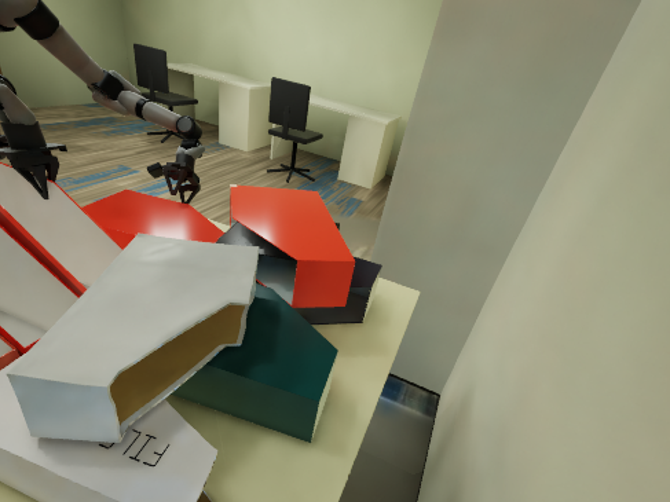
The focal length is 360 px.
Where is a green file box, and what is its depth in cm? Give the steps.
Location: (282, 350)
Opposite edges: (240, 419), (282, 298)
Span in pixels = sqrt((282 - 240)^2 + (419 - 298)^2) = 128 px
Real span ≈ 24.4 cm
Depth = focal length * real span / span in pixels = 360 * 24.4 / 128 = 68.6 cm
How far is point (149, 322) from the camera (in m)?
0.491
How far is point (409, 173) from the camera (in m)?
1.334
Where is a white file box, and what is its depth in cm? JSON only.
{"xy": [130, 337], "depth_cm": 46.2}
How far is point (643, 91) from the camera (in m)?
0.689
